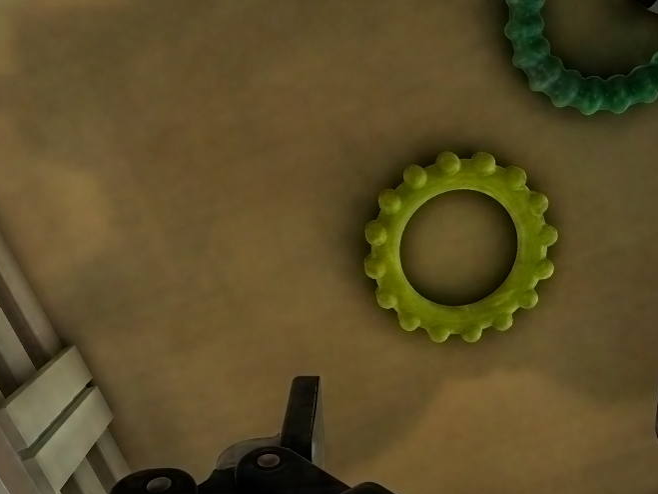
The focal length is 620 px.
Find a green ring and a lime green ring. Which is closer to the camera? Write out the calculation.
Green ring: pixel (630, 88), depth ≈ 19.6 cm
Lime green ring: pixel (438, 325), depth ≈ 22.1 cm
Depths: 19.6 < 22.1
Closer: green ring
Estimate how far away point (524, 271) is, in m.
0.22
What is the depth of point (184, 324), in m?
0.23
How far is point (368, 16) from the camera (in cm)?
20.0
